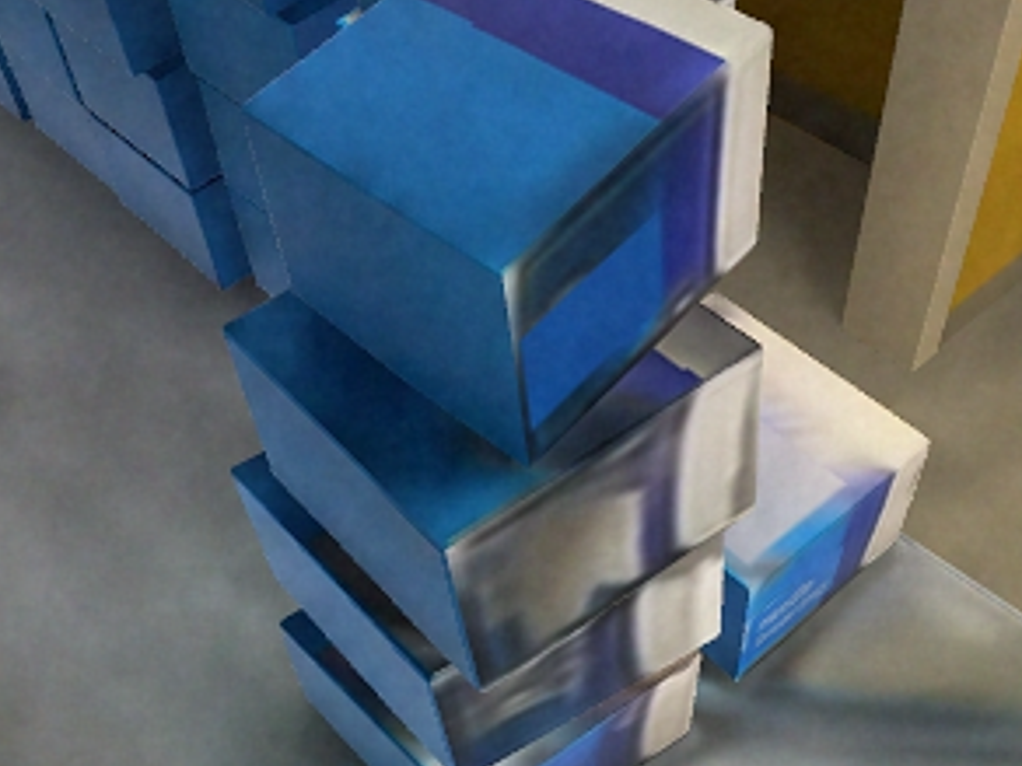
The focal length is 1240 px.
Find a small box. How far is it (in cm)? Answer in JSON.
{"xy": [390, 162], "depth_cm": 11.4}
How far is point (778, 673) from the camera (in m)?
0.197
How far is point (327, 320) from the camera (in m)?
0.142
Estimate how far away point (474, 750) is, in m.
0.158
